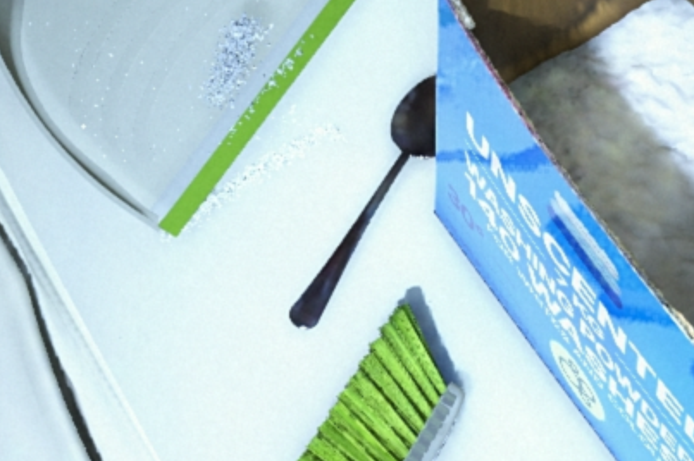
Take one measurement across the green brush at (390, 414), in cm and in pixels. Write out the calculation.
True size ≈ 5.8 cm
Endpoints: (347, 388), (442, 447)
Size in the image = sqrt((442 - 347)^2 + (447 - 388)^2) = 112 px
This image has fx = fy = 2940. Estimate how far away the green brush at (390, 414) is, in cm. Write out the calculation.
Depth = focal length * true size / size in the image = 2940 * 5.8 / 112 = 152.2 cm
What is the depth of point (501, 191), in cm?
147.5
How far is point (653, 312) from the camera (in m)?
1.352
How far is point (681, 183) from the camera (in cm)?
151.8
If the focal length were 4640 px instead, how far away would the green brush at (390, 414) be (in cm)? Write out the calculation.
Depth = focal length * true size / size in the image = 4640 * 5.8 / 112 = 240.3 cm
